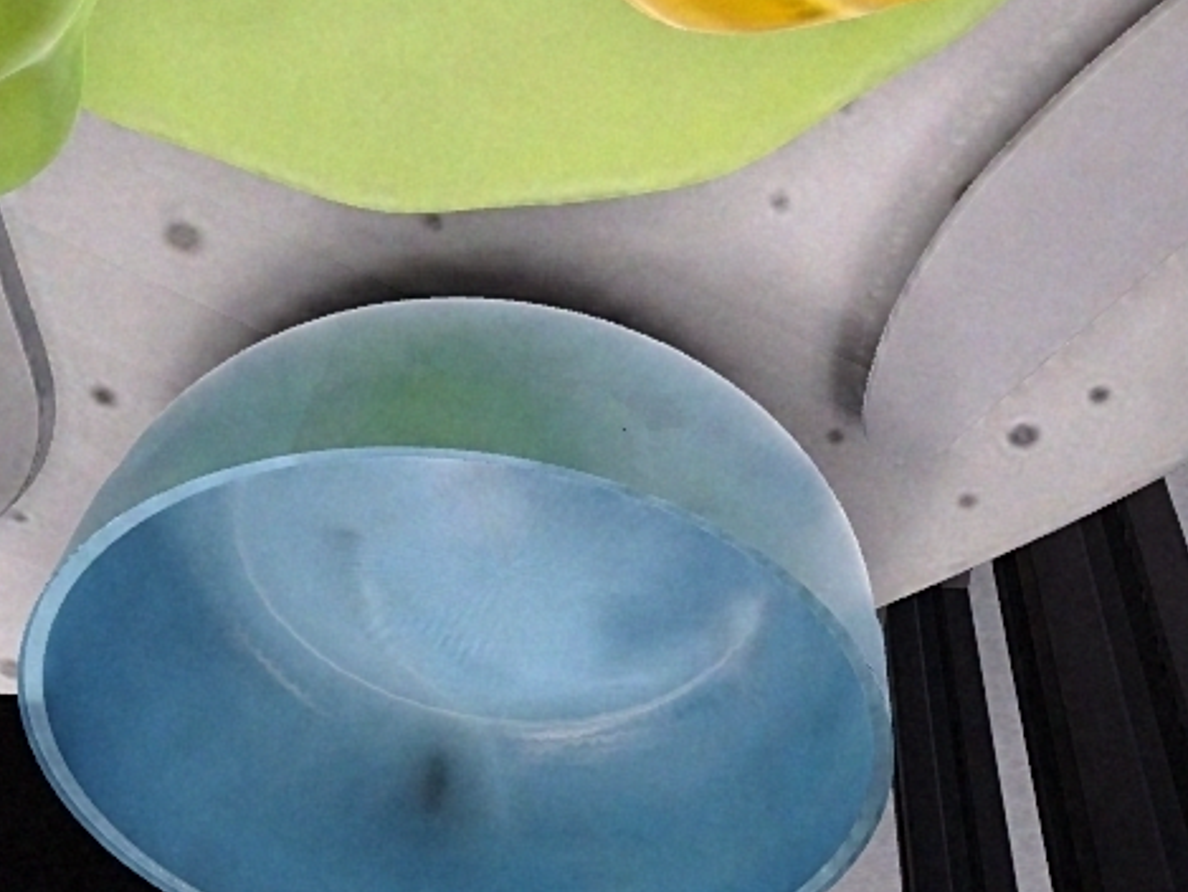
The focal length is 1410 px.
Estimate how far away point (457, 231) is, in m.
0.12
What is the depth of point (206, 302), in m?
0.13
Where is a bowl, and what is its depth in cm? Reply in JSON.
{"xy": [561, 563], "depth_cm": 14.0}
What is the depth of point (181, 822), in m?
0.14
